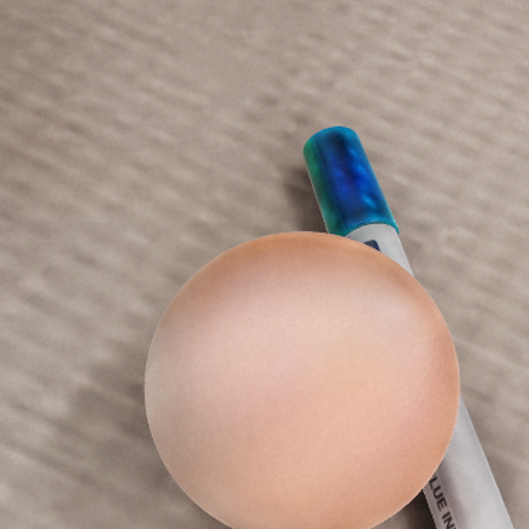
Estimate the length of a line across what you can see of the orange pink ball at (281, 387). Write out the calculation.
True size ≈ 5.8 cm
Edge pixels: (145, 387), (459, 387)
Apparent size = 459 − 145 = 314 px
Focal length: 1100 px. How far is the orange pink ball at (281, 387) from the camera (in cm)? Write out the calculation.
Distance = focal length × true size / apparent size = 1100 × 5.8 / 314 = 20.3 cm
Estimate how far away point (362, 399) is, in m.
0.19
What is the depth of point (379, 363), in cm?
19.4
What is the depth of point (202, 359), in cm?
19.4
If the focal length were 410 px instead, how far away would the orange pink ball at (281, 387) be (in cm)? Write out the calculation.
Distance = focal length × true size / apparent size = 410 × 5.8 / 314 = 7.6 cm
